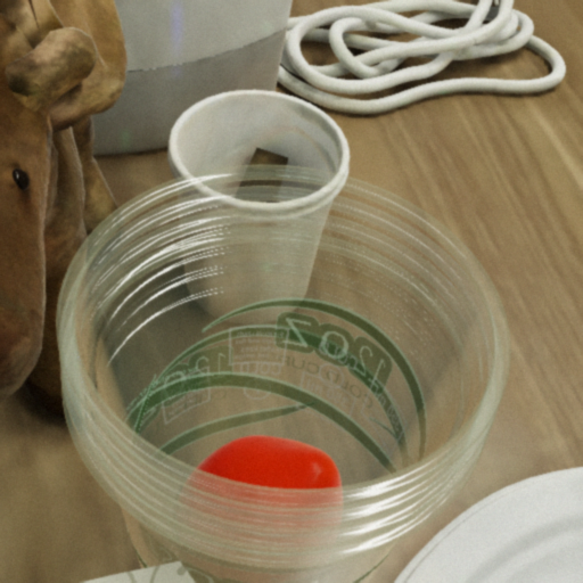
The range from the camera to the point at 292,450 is 29.0 centimetres.
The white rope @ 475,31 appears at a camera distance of 51.7 centimetres.
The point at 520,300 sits 43.7 centimetres from the camera.
